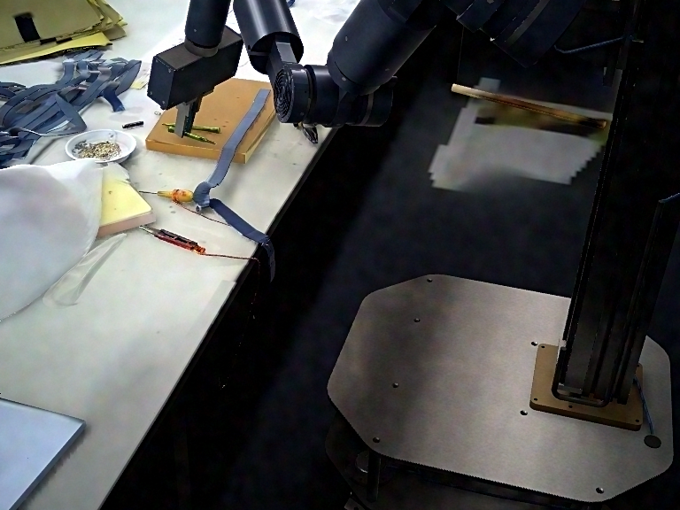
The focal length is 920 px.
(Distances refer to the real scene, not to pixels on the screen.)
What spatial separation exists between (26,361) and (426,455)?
27.10 inches

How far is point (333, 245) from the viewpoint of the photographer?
271.1 cm

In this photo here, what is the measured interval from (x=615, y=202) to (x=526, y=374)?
43.6 centimetres

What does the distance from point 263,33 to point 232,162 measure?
372 mm

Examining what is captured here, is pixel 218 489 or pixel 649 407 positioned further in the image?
pixel 218 489

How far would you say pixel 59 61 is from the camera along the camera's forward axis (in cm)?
180.9

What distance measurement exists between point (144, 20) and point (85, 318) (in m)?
1.041

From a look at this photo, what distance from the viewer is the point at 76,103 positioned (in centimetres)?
161.9

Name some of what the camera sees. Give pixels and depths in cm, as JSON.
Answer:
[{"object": "blue strap", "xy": [198, 193], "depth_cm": 137.5}]

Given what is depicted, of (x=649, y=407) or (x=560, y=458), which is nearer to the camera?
(x=560, y=458)

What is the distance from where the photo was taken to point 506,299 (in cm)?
186.1

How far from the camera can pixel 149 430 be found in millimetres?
1015

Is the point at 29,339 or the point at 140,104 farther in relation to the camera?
the point at 140,104

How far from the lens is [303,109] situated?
1.124 m

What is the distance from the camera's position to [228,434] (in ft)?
6.788

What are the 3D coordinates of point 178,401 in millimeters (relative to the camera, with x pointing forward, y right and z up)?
(1176, -207, -187)

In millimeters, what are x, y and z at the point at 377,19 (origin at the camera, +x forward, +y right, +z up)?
(970, 40, 249)

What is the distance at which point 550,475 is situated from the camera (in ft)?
4.839
